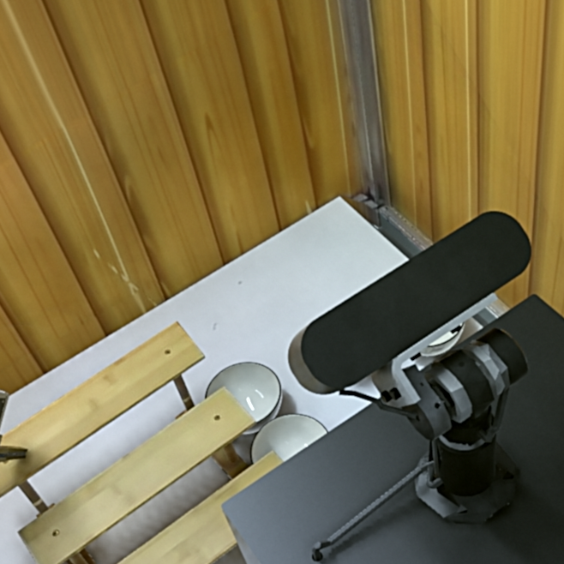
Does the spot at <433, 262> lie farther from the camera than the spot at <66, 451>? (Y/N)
N
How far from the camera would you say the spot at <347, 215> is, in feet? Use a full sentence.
The camera is separated from the spot at <347, 215> by 5 feet.
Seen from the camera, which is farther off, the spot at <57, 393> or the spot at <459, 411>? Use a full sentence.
Out of the spot at <57, 393> and the spot at <459, 411>, the one further from the camera is the spot at <57, 393>.
